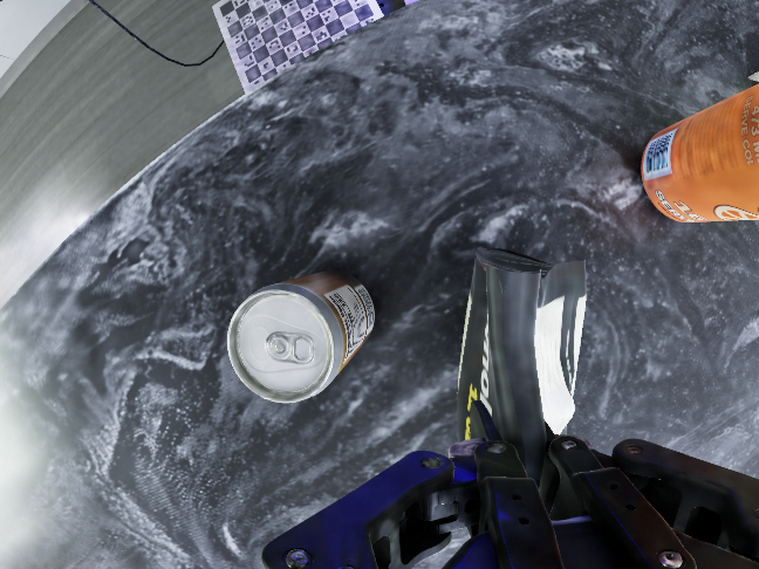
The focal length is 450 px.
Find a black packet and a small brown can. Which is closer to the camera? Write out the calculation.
Black packet: at (510, 307), depth ~ 12.6 cm
Small brown can: at (322, 310), depth ~ 20.1 cm
Compare the depths: 12.6 < 20.1
Closer: black packet
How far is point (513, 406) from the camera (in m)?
0.126
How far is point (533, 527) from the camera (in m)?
0.081
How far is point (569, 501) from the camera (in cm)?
10.6
